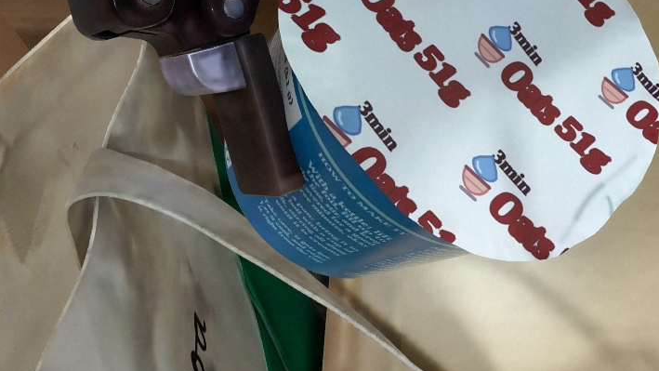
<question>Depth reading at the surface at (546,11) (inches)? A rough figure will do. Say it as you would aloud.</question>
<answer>Nine inches.</answer>
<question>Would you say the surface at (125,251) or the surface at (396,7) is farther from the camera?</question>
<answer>The surface at (125,251).</answer>
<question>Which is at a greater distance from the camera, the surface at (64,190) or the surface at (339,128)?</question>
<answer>The surface at (64,190).</answer>
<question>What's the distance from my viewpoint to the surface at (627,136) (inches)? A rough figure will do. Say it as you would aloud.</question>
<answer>Eight inches.</answer>
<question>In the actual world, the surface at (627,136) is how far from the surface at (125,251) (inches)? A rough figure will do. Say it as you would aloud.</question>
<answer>Eight inches.</answer>
